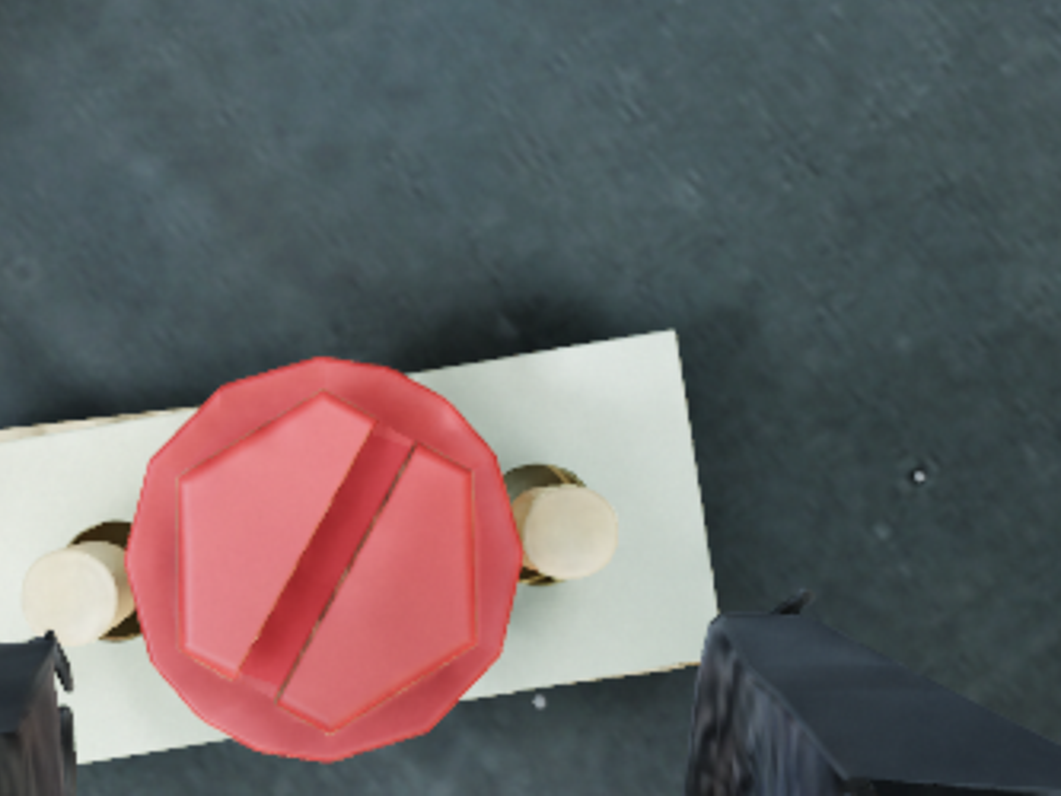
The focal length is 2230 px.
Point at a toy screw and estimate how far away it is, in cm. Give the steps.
Position in the image: (361, 552)
Endpoints: (270, 373), (377, 748)
Size in pixels = sqrt((377 - 270)^2 + (748 - 373)^2) = 390 px
Real size ≈ 3.3 cm
Distance = focal length * real size / size in pixels = 2230 * 3.3 / 390 = 18.9 cm
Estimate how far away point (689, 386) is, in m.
0.23
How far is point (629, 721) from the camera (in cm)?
22.4
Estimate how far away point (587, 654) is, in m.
0.21
